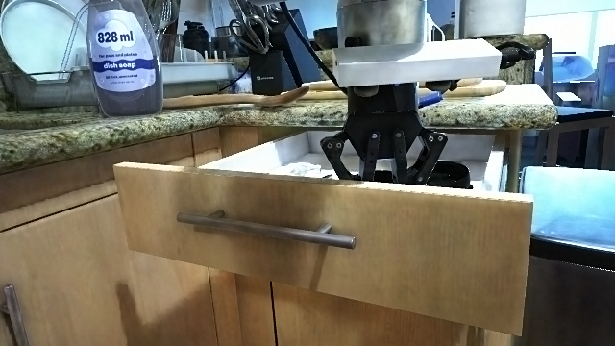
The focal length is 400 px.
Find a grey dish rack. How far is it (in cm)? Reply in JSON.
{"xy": [72, 91], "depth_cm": 83.5}
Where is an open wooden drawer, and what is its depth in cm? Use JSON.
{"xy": [463, 268], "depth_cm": 33.4}
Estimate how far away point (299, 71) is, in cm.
105.7
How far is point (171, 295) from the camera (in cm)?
74.8
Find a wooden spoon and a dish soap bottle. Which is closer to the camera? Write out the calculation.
Wooden spoon: pixel (264, 102), depth ~ 72.5 cm
Dish soap bottle: pixel (135, 63), depth ~ 65.9 cm
Compare the depths: 65.9 < 72.5
Answer: dish soap bottle
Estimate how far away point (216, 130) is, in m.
0.83
